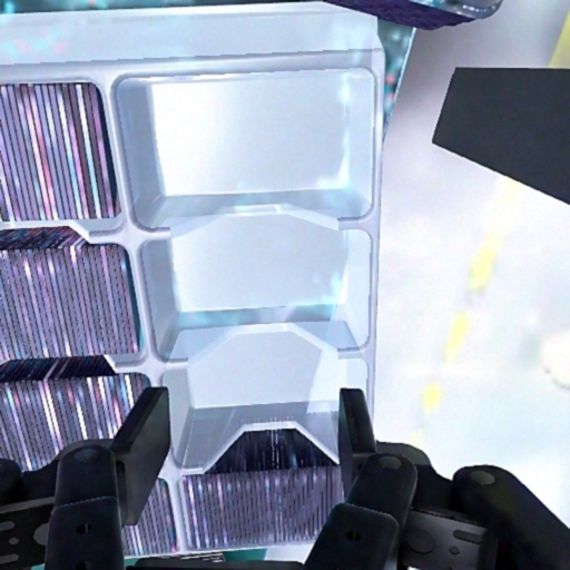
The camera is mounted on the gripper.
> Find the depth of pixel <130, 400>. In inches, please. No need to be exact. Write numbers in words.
nine inches
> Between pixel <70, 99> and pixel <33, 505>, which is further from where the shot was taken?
pixel <70, 99>
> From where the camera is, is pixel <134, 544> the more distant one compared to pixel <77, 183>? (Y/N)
Y
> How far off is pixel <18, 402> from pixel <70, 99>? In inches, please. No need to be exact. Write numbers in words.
five inches
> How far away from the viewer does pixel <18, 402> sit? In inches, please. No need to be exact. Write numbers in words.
nine inches
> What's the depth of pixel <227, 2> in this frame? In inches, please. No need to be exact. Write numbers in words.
eight inches
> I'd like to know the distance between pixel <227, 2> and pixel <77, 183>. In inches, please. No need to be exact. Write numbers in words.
four inches
